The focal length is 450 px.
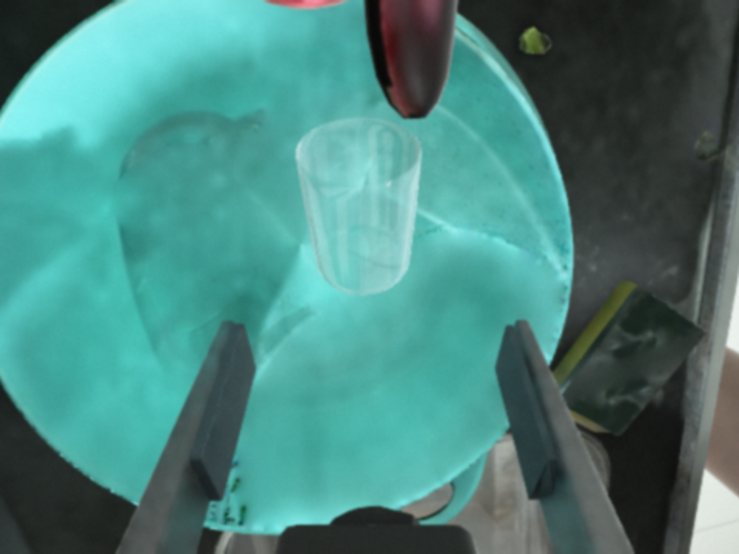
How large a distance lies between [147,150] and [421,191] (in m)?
0.133

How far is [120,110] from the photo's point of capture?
0.557ft

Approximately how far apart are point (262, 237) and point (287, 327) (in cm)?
5.6

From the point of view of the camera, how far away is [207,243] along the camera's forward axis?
9.69 inches

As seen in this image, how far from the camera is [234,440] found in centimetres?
12.4

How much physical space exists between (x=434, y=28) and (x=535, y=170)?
0.121m

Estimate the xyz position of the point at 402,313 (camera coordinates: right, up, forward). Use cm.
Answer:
(2.0, -2.2, 26.6)

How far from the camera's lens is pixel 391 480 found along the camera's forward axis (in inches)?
8.62

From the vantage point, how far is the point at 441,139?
20.7 centimetres

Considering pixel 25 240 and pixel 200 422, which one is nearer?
pixel 200 422

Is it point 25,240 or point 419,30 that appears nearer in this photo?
point 419,30

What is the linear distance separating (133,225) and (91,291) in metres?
0.036

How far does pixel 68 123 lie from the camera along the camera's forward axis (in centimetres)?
15.5

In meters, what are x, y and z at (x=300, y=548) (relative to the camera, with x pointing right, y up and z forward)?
(-0.008, -0.030, 0.050)

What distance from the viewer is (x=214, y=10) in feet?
0.477

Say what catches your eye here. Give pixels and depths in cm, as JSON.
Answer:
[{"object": "glass", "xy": [373, 193], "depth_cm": 18.0}]

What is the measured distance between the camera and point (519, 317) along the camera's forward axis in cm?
21.1
